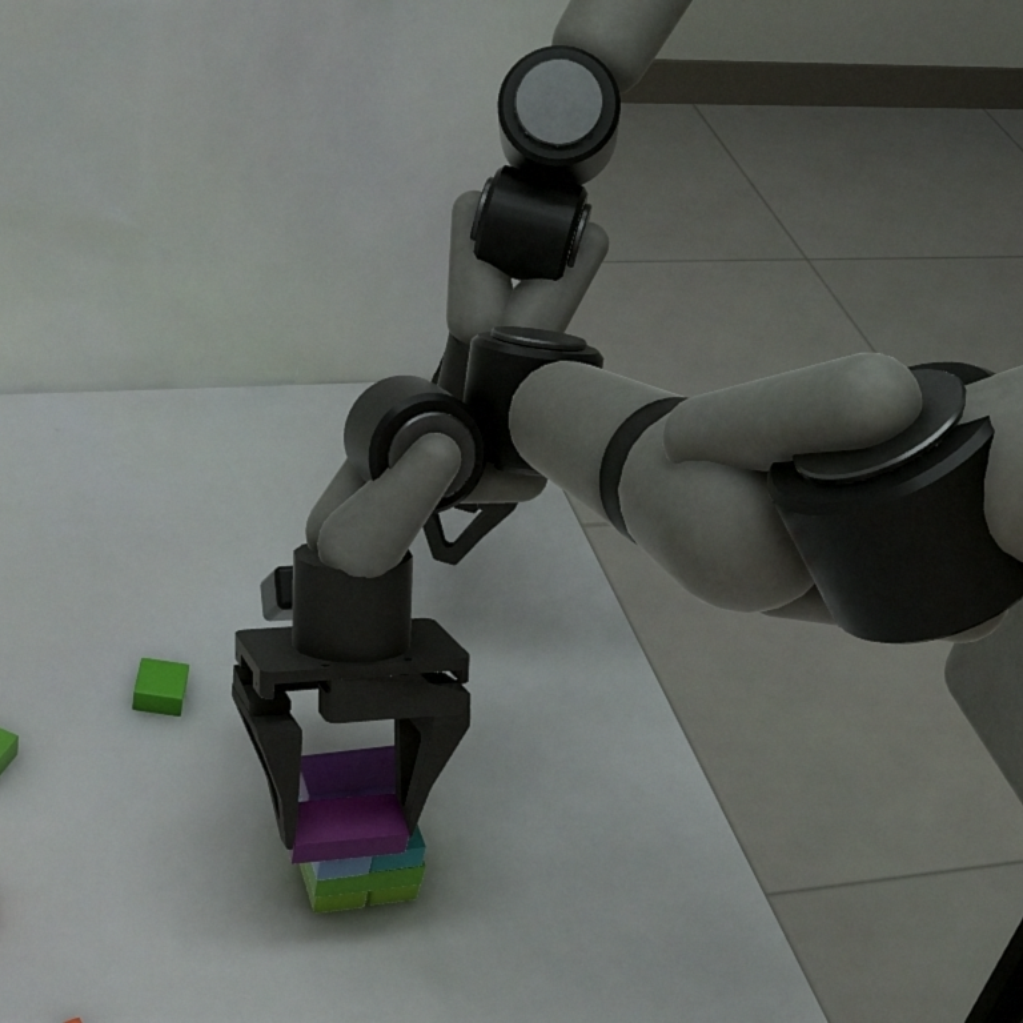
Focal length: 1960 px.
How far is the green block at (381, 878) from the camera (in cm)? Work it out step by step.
Actual span ≈ 6.0 cm
Edge pixels: (309, 880), (423, 877)
Span in pixels = √((423 - 309)² + (880 - 877)²) = 114 px
Depth = focal length × actual span / span in pixels = 1960 × 6.0 / 114 = 103.2 cm
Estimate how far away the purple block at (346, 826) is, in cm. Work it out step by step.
Actual span ≈ 3.0 cm
Edge pixels: (344, 797), (349, 858)
Span in pixels = √((349 - 344)² + (858 - 797)²) = 61 px
Depth = focal length × actual span / span in pixels = 1960 × 3.0 / 61 = 96.4 cm
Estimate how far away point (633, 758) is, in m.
1.144
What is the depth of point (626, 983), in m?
1.017
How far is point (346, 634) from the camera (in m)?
0.910
